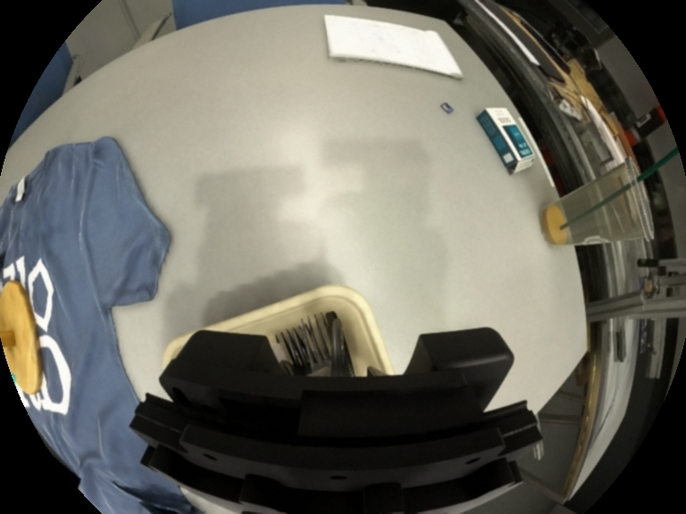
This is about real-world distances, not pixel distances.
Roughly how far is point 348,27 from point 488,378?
0.429 m

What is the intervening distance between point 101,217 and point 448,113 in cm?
42.4

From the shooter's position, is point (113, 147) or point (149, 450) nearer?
point (149, 450)

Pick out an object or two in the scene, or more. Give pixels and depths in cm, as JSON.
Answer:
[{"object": "plastic cup", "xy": [602, 203], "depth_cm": 15.8}, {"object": "white paper napkin", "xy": [377, 41], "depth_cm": 25.5}, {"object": "small teal box", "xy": [512, 154], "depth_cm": 25.1}, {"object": "dark fork", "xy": [322, 365], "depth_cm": 17.1}, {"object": "black plastic utensil", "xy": [339, 340], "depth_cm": 15.8}]

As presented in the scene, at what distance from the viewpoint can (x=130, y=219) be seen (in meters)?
0.166

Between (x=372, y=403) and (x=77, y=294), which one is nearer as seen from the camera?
(x=372, y=403)

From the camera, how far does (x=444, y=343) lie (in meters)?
0.044

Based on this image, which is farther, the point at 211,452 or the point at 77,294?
the point at 77,294

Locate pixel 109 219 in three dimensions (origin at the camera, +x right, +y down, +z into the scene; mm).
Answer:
(-234, -37, 161)

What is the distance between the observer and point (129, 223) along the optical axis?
0.544 feet

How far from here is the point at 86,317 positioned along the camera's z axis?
142mm

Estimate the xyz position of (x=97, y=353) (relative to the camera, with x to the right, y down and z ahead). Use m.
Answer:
(-0.247, 0.098, 0.140)

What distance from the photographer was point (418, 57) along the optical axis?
0.264m

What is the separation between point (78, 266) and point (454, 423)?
32.1 centimetres

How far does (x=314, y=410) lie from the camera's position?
0.106 feet

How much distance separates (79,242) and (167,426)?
0.281m

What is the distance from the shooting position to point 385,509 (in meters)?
0.021

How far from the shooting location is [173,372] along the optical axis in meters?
0.035
